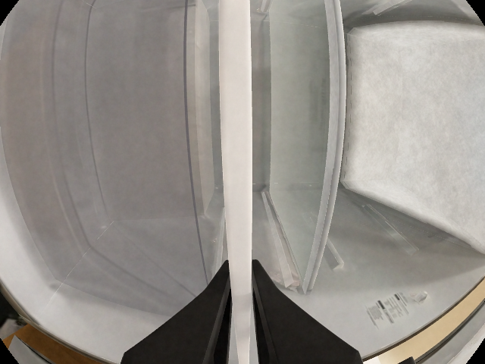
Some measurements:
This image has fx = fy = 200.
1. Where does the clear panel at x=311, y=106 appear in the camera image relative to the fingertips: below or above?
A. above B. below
A
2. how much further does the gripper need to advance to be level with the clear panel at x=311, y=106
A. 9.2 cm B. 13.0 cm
B
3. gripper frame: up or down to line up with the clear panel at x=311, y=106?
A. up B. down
A
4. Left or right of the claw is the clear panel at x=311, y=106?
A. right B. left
A
